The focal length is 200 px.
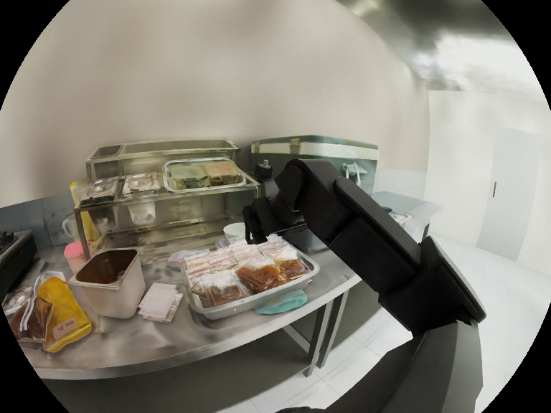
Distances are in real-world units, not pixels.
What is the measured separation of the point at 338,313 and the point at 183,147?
978 millimetres

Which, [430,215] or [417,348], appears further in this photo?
[430,215]

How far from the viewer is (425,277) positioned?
17.3 centimetres

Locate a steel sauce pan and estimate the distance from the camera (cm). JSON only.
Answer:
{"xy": [100, 288], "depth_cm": 26.9}

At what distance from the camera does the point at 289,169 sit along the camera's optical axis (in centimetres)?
26.2

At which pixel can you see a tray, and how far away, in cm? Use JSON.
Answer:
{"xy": [237, 304], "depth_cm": 34.9}

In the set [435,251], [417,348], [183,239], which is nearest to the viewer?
[417,348]

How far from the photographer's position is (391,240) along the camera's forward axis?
20.0 centimetres

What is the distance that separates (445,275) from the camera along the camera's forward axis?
0.16 metres

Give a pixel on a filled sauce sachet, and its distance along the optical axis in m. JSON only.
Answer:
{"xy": [268, 272], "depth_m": 0.449}

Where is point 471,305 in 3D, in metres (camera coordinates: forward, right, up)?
(0.142, 0.244, -0.123)

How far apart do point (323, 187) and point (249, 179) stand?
0.49m

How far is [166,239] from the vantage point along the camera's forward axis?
72.7cm

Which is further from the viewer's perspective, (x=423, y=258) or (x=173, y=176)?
(x=173, y=176)

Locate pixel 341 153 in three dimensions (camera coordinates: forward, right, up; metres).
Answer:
(0.596, 0.207, 0.166)

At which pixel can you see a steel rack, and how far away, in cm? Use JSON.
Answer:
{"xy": [254, 186], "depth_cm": 64.5}

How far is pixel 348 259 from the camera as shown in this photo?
23.8cm

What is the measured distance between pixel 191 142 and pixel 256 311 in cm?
69.9

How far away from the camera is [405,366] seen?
74mm

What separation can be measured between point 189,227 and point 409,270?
0.86 meters

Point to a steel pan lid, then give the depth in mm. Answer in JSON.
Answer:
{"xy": [100, 191], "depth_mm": 417}

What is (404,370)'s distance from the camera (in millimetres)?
69
